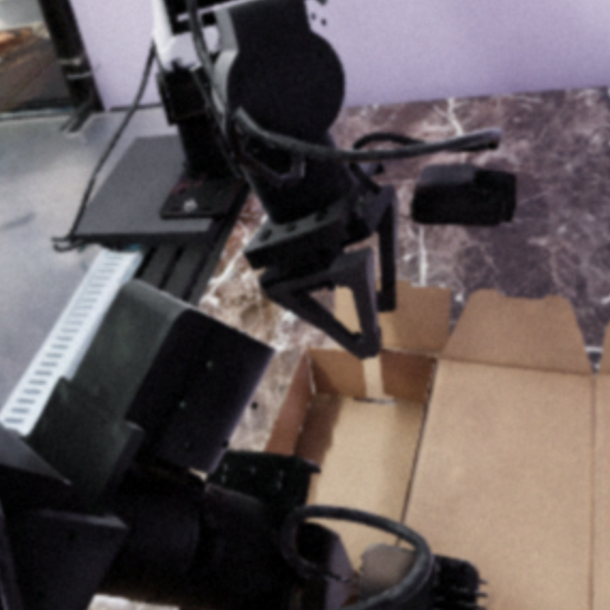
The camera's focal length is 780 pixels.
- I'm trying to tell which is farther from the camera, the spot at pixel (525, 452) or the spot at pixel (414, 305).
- the spot at pixel (414, 305)
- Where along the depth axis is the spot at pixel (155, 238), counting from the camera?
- around 77.0 centimetres
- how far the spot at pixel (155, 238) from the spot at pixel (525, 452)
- around 44.0 centimetres
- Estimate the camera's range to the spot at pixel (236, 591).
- around 34.8 centimetres
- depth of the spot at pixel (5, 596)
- around 22.5 centimetres
